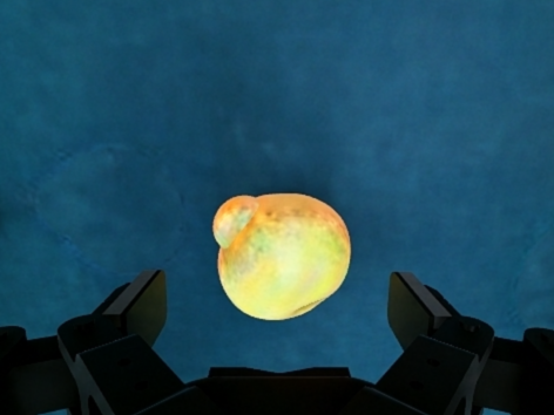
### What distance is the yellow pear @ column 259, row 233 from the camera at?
7.3 in

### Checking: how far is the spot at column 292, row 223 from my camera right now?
7.4 in

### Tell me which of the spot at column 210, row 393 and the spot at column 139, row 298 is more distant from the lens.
the spot at column 139, row 298

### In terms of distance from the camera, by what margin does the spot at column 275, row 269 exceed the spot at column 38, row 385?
3.5 in

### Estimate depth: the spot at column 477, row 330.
3.8 in

